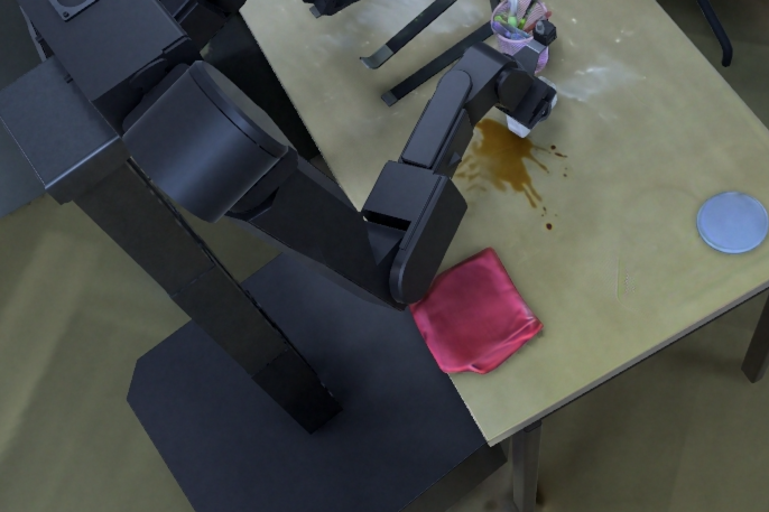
### As seen in the photo, which lies farther from the camera: the blue round coaster at pixel 741,230 or the black laptop stand at pixel 481,36?
The black laptop stand

### Let me know whether the blue round coaster at pixel 741,230 exceeds 0.2 m in width.
No

### Give me the depth of the pink cloth at pixel 484,322. A rough figure will do.
1.4 m

